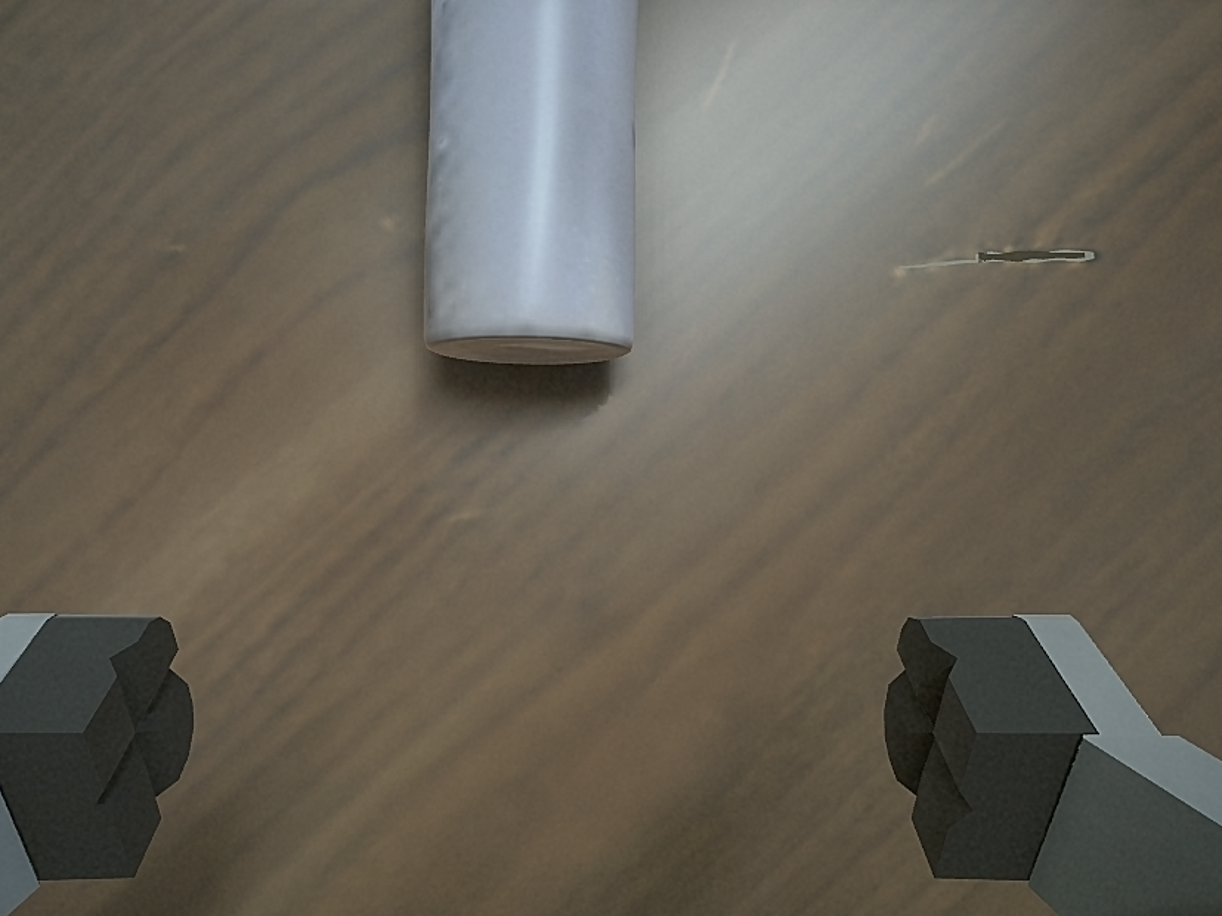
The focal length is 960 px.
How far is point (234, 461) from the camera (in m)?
0.175
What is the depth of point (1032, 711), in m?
0.077
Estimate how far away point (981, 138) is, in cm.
17.6
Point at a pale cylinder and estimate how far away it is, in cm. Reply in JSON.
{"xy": [500, 121], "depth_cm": 14.7}
